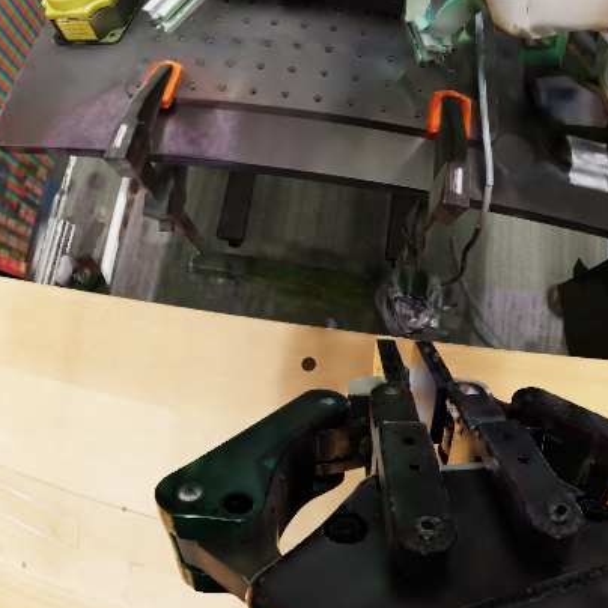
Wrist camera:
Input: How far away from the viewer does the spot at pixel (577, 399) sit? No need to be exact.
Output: 27 cm or so.
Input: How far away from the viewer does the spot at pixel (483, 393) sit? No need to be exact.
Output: 12 cm or so.
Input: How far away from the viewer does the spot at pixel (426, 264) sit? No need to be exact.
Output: 116 cm or so.
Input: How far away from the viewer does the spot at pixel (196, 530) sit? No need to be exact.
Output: 8 cm or so.
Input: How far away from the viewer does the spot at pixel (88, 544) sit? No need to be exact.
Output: 27 cm or so.
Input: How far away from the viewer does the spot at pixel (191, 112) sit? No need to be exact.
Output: 33 cm or so.
